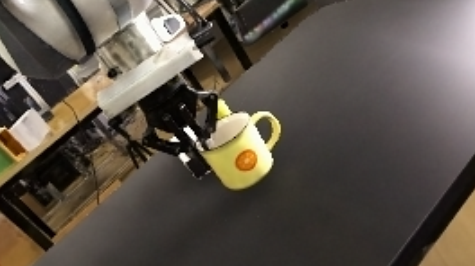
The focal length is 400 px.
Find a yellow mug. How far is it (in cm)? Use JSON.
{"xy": [240, 151], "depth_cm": 56.6}
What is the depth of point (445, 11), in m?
0.734
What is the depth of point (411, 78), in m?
0.630
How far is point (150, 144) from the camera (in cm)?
57.8
